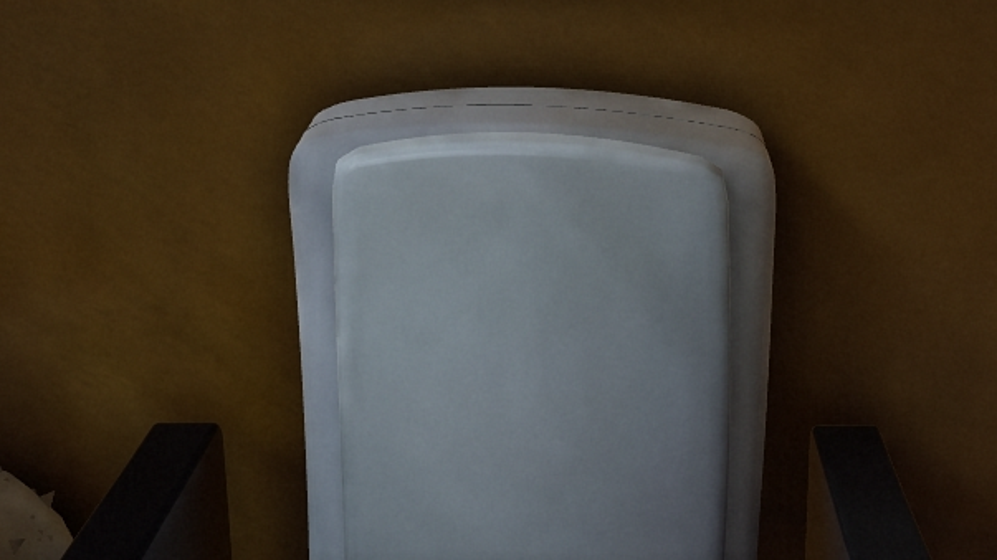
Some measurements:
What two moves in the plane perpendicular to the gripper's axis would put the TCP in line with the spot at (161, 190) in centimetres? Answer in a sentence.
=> The horizontal and vertical correction to target the spot at (161, 190) is 4.0 centimetres left and 3.2 centimetres up.
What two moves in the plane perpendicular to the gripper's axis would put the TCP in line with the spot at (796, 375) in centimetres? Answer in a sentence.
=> The horizontal and vertical correction to target the spot at (796, 375) is 3.1 centimetres right and 1.0 centimetres up.
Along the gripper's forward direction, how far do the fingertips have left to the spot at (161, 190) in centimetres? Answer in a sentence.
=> To be level with the spot at (161, 190), the gripper must still advance 0.7 centimetres.
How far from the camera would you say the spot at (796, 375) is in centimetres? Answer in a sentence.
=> The depth of the spot at (796, 375) is 17.4 centimetres.
